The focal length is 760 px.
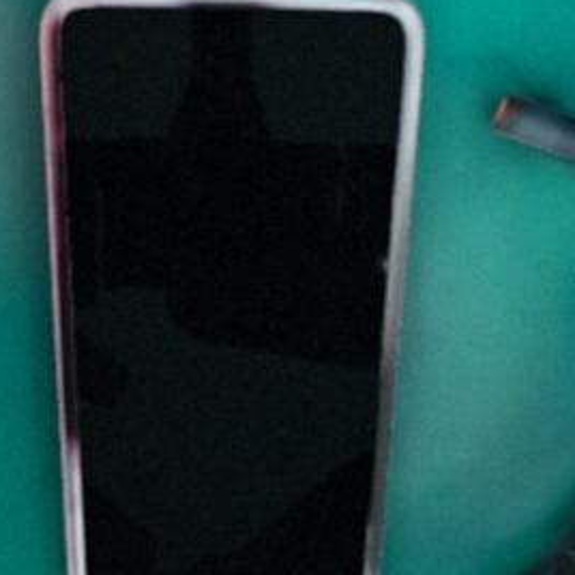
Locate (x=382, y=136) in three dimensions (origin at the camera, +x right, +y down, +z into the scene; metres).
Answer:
(0.019, -0.031, 0.157)

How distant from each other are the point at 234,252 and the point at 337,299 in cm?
2.5

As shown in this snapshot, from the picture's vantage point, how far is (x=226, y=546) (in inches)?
7.38

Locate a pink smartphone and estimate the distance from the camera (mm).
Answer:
(273,370), 173 mm

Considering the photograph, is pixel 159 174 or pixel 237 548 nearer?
pixel 159 174

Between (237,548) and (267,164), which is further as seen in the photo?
(237,548)

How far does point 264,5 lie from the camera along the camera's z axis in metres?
0.15

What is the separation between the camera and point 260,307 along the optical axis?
0.17m

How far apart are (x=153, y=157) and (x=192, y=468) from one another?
0.241ft

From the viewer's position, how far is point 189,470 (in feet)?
0.59

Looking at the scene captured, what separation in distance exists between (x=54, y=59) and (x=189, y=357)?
0.228ft

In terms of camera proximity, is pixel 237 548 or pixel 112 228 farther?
pixel 237 548

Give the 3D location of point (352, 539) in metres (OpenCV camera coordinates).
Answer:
(0.015, 0.060, 0.190)

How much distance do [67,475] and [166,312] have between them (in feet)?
0.15

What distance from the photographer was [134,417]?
0.571 ft

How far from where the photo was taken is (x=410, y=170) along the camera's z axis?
159mm

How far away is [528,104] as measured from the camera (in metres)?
0.16

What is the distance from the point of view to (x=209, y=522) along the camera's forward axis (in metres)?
0.18
